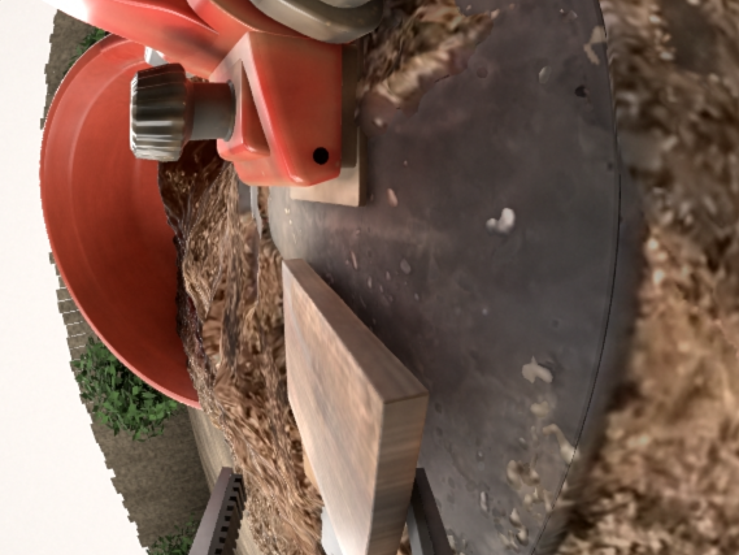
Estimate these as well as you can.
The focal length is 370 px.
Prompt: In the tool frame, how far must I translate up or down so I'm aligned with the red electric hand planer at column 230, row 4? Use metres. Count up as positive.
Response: +0.163

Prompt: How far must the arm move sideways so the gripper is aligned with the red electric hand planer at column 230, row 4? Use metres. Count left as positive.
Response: +0.033

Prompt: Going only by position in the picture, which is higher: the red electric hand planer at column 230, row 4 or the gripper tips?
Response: The red electric hand planer at column 230, row 4

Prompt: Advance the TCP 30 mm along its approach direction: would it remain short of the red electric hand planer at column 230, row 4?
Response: Yep

